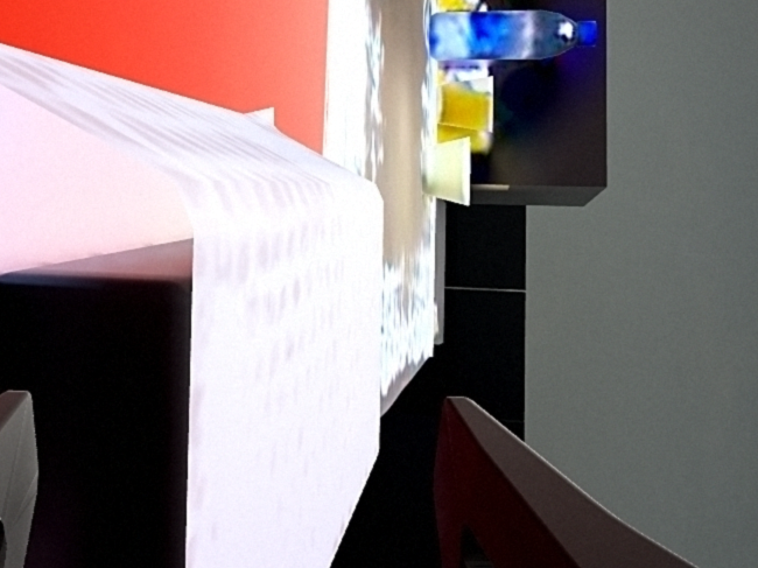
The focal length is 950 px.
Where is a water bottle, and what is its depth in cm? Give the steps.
Location: (449, 41)
Endpoints: (429, 36), (595, 34)
Span in pixels = √((595 − 429)² + (36 − 34)²) = 166 px
Physical span ≈ 20.4 cm
Distance from the camera = focal length × physical span ÷ span in pixels = 950 × 20.4 ÷ 166 = 116.7 cm
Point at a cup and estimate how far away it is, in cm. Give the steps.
Location: (448, 179)
Endpoints: (446, 142), (446, 199)
Span in pixels = 199 − 142 = 57 px
Physical span ≈ 6.7 cm
Distance from the camera = focal length × physical span ÷ span in pixels = 950 × 6.7 ÷ 57 = 111.7 cm
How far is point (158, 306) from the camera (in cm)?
13.8
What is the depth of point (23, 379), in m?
0.14
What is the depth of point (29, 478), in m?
0.11
